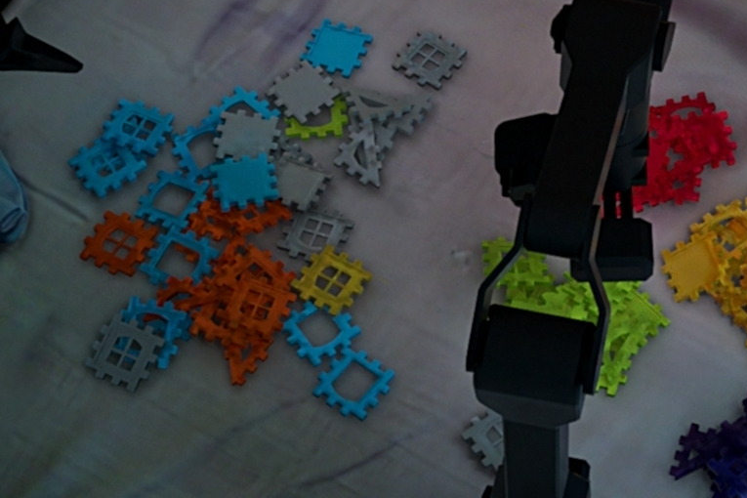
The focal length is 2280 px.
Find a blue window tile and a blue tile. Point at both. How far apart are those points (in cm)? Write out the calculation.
Blue window tile: pixel (135, 144), depth ≈ 196.1 cm
Blue tile: pixel (345, 340), depth ≈ 187.0 cm
Difference in the image plane ≈ 24.9 cm
Depth difference = 196.1 − 187.0 = 9.1 cm
Total distance = √(difference in the image plane² + depth difference²) = √(24.9² + 9.1²) = 26.5 cm
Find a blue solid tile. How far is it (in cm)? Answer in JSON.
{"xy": [340, 47], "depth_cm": 203.9}
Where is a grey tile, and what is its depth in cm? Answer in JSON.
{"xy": [428, 39], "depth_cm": 204.5}
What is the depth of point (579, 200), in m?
1.445
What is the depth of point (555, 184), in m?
1.456
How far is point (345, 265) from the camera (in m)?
1.906
